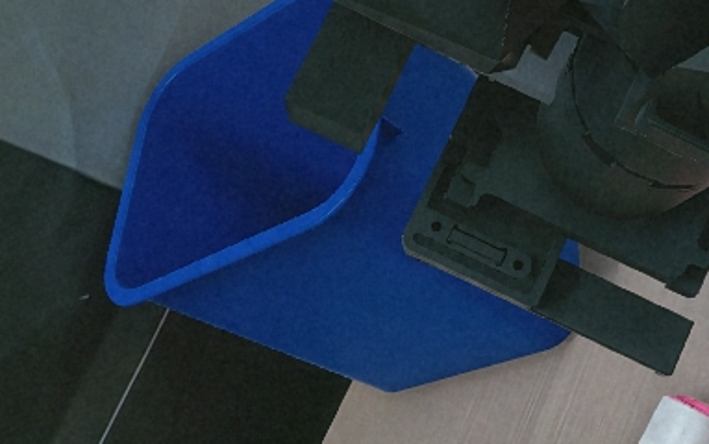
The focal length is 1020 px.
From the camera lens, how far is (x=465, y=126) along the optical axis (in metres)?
0.334

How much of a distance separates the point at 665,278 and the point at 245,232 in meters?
0.478

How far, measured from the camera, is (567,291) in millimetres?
343

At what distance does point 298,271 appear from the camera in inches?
23.91

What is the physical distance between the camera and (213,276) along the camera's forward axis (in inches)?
24.33

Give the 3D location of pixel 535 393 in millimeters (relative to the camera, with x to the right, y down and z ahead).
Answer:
(124, 117, 697)

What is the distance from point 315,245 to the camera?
578 mm

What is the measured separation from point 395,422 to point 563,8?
0.588 m

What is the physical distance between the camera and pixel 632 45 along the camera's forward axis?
0.609 ft

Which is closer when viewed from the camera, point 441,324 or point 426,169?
point 426,169

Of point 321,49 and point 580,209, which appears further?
point 580,209

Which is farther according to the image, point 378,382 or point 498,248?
point 378,382

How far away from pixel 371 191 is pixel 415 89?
8.5cm

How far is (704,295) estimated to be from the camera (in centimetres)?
63.9

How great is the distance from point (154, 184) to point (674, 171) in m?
0.514

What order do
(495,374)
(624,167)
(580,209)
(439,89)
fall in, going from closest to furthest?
(624,167)
(580,209)
(439,89)
(495,374)

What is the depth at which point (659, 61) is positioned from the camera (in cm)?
18.6

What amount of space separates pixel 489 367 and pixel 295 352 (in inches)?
5.53

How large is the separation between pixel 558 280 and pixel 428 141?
0.262 metres

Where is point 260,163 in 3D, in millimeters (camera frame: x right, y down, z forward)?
(-73, -45, 793)

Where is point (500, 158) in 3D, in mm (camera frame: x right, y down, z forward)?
(47, -20, 326)

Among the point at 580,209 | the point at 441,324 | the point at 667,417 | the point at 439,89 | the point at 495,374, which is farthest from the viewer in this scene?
the point at 495,374

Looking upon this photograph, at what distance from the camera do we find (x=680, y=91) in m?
0.176
